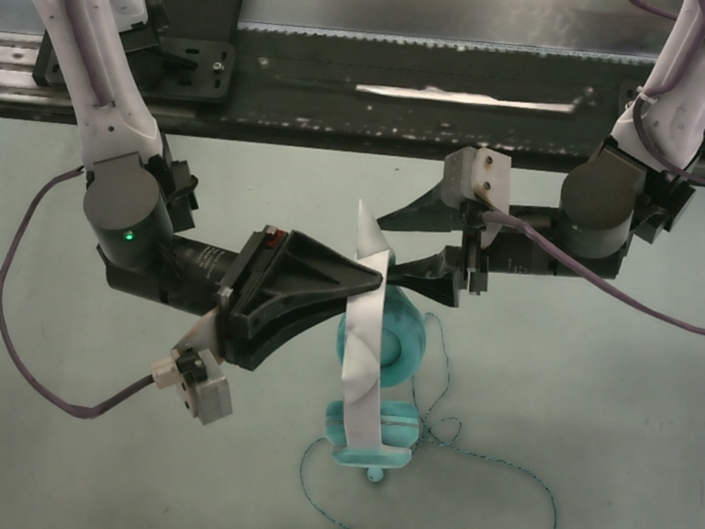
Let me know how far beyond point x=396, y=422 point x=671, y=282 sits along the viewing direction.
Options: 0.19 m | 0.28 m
0.19 m

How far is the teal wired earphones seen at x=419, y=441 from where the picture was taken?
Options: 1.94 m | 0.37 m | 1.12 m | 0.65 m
1.12 m

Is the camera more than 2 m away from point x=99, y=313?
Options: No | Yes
No

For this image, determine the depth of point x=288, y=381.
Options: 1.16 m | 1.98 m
1.16 m

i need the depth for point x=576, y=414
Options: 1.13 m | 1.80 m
1.13 m

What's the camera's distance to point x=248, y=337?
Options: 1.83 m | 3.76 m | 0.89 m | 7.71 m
0.89 m

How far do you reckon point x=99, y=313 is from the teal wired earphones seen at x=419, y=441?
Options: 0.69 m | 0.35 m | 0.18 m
0.35 m

